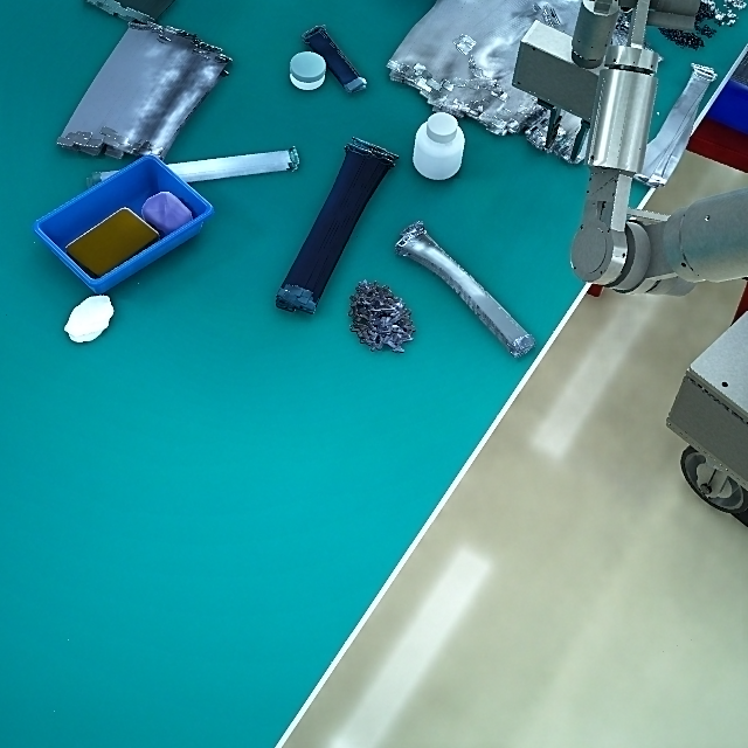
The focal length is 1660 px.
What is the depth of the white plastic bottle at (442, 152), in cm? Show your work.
Real span ≈ 6.6 cm
Endpoints: (414, 148), (462, 156)
Span in pixels = √((462 - 414)² + (156 - 148)²) = 49 px
Distance = focal length × real span / span in pixels = 1660 × 6.6 / 49 = 223.6 cm
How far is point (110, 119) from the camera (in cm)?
224.7
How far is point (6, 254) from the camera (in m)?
2.141
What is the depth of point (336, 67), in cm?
233.8
